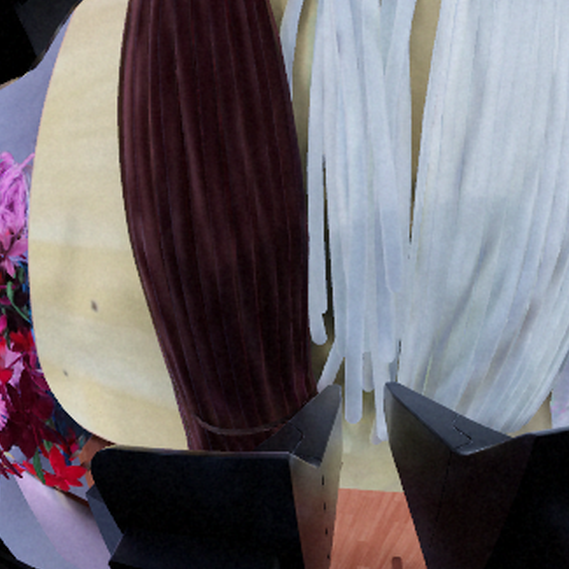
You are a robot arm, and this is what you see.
- From where this photo was taken, how far away is the pink flower near column 9, row 202? Tell me briefly.
- Around 45.9 cm.
- Ranking the loose white pipe cleaner near column 351, row 365 and the red flower bouquet near column 34, row 422 by distance from the camera, which comes out farther? Tell me briefly.
- The more distant is the red flower bouquet.
- What is the Euclidean distance between the pink flower near column 9, row 202 and the loose white pipe cleaner near column 351, row 365? Tell me briefly.
- Best guess: 65.1 cm.
- In this photo, does the spot at column 442, row 363 lie less than 5.5 cm from the point the shot was taken from?
- no
- Now find how far the red flower bouquet near column 34, row 422 is from the spot at column 433, row 345. Tell me briefly.
- About 58.4 cm apart.
- How far does the spot at column 226, row 379 lie from the point of view of this shot? Tell me briefly.
- 10.1 cm or so.
